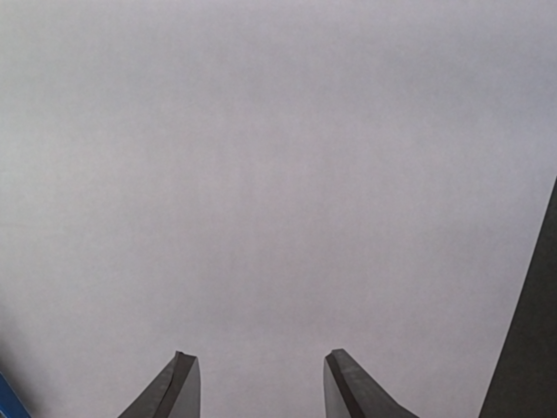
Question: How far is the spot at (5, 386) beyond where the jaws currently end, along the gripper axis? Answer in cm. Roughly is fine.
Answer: ~9 cm

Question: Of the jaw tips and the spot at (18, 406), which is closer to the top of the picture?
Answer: the jaw tips

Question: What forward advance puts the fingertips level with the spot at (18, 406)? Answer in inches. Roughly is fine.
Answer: ~3 in

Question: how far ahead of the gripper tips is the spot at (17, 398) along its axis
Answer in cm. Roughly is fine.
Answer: ~8 cm

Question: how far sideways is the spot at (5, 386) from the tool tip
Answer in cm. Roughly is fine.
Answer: left 12 cm

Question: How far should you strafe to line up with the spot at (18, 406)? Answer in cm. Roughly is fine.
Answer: left 12 cm

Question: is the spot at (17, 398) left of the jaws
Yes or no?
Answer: yes

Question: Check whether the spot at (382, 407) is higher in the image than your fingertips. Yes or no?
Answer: no

